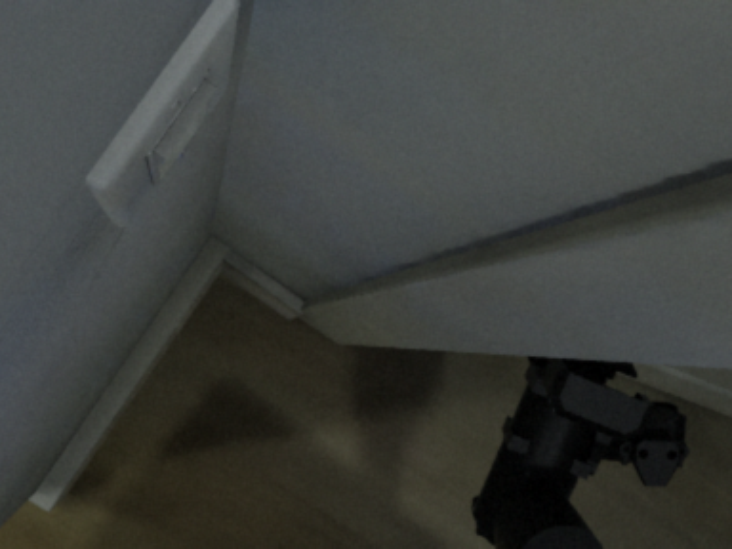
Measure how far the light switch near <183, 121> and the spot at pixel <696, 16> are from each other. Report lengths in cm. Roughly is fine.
17 centimeters
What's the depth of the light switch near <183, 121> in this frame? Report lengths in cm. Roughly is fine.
34 centimeters
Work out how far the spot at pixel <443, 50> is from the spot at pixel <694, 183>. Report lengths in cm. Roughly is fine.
8 centimeters
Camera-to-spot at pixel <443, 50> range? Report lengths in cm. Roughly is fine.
34 centimeters
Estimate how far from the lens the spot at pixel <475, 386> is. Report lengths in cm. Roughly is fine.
157 centimeters
